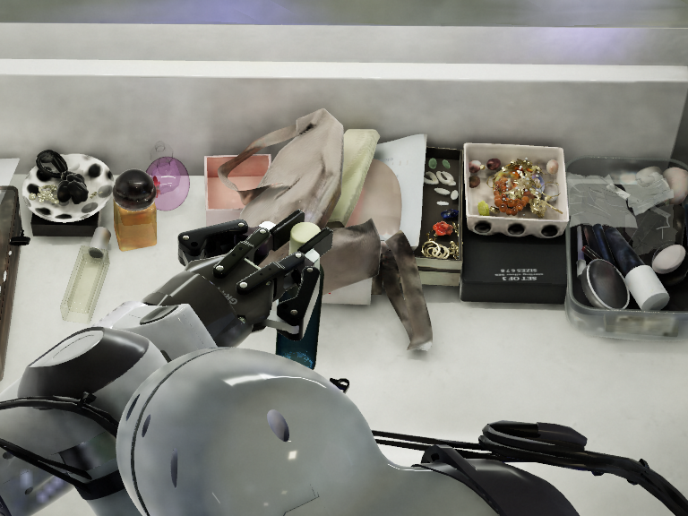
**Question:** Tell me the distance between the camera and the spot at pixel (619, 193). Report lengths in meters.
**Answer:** ~1.67 m

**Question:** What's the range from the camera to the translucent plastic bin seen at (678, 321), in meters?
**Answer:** ~1.55 m

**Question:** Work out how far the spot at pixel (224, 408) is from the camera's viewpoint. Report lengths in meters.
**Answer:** ~0.72 m

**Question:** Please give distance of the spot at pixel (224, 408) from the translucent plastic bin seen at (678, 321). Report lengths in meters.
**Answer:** ~0.92 m

